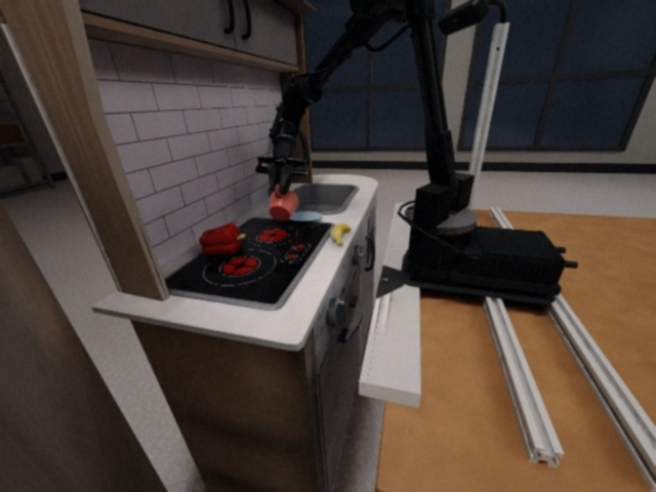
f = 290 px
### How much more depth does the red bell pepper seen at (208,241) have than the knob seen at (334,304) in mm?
65 mm behind.

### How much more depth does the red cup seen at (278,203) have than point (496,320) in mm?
183 mm behind.

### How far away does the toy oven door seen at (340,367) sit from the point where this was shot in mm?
522 mm from the camera.

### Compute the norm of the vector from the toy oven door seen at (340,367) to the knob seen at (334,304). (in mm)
It's about 191 mm.

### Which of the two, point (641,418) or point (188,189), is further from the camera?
That would be point (188,189).

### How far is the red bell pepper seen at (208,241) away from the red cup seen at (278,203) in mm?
Best guess: 147 mm.

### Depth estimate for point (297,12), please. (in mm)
697 mm.

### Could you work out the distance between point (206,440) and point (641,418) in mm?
601 mm or so.

